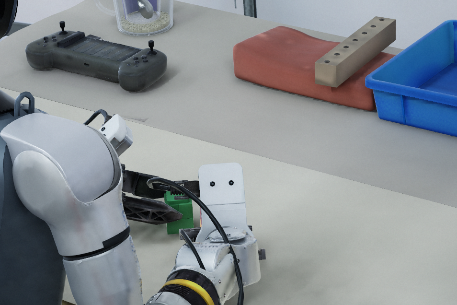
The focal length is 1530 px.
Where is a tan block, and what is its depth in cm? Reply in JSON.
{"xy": [362, 43], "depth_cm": 208.9}
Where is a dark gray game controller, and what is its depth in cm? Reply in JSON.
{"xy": [151, 65], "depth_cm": 217.1}
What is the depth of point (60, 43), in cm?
225.4
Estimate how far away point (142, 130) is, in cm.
206.2
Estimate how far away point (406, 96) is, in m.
1.988
